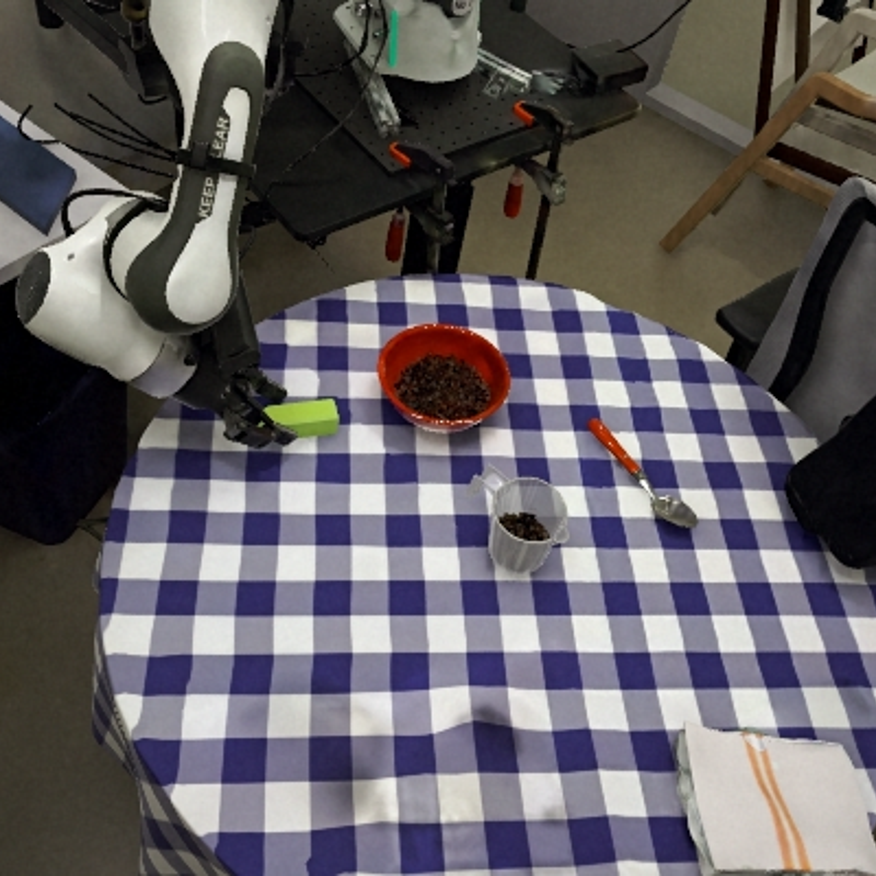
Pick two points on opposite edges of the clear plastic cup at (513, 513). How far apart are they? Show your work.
Physical size ≈ 11.4 cm
Edges: (475, 475), (549, 549)
Apparent size = √((549 − 475)² + (549 − 475)²) = 105 px
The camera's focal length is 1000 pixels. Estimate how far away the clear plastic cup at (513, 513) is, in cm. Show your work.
Depth = focal length × physical size / apparent size = 1000 × 11.4 / 105 = 108.6 cm
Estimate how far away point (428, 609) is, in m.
1.08
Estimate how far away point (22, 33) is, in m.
2.03
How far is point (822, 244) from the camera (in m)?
1.20
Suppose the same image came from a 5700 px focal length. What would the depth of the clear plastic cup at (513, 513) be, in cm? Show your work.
Depth = focal length × physical size / apparent size = 5700 × 11.4 / 105 = 618.9 cm
